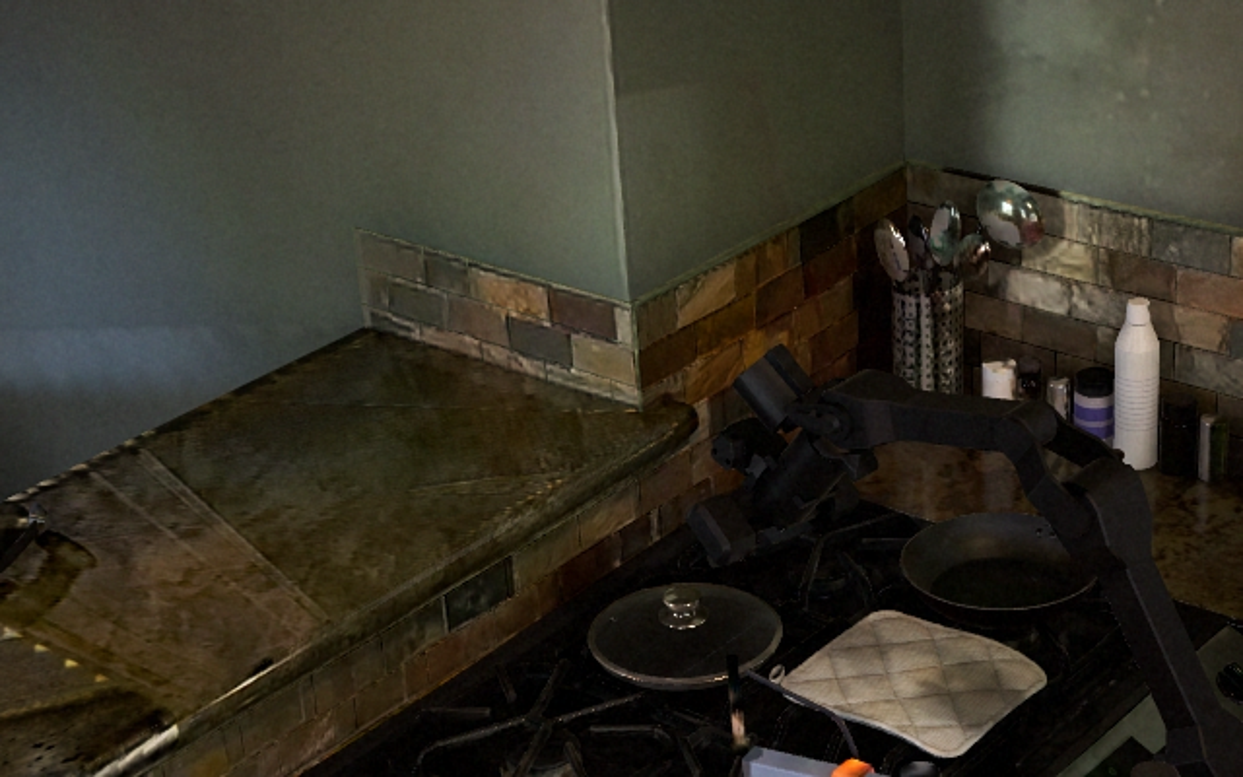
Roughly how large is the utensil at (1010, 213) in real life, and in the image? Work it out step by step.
Physical size: about 7.8 cm
Edge pixels: (1009, 248), (1012, 183)
Apparent size = sqrt((1012 - 1009)^2 + (248 - 183)^2) = 65 px
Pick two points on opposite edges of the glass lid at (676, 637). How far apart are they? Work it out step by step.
Physical size: about 18.9 cm
Edge pixels: (588, 637), (780, 637)
Apparent size = 780 - 588 = 192 px
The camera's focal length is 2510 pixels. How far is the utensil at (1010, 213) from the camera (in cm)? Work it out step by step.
Depth = focal length * physical size / apparent size = 2510 * 7.8 / 65 = 301.2 cm
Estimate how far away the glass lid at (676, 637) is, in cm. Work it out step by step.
Depth = focal length * physical size / apparent size = 2510 * 18.9 / 192 = 247.1 cm
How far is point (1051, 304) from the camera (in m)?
2.96
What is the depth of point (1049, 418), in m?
2.14
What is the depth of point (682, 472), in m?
2.81
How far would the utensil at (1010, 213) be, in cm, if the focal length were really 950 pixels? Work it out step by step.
Depth = focal length * physical size / apparent size = 950 * 7.8 / 65 = 114.0 cm
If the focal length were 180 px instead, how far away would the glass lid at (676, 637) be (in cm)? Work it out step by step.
Depth = focal length * physical size / apparent size = 180 * 18.9 / 192 = 17.7 cm
